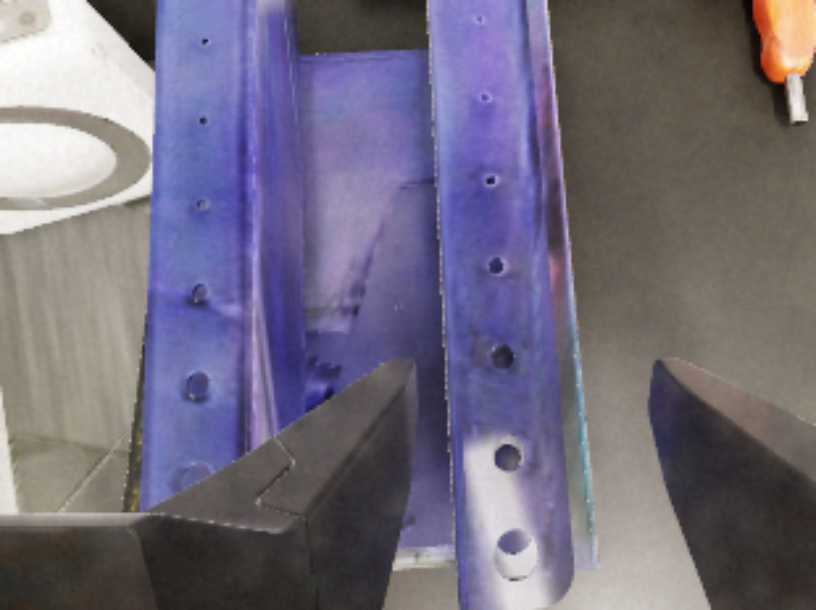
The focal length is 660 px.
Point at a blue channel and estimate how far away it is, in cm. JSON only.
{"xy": [425, 203], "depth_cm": 24.3}
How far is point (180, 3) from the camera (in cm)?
16.8
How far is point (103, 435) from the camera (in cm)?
117.2
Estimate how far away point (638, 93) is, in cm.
25.6
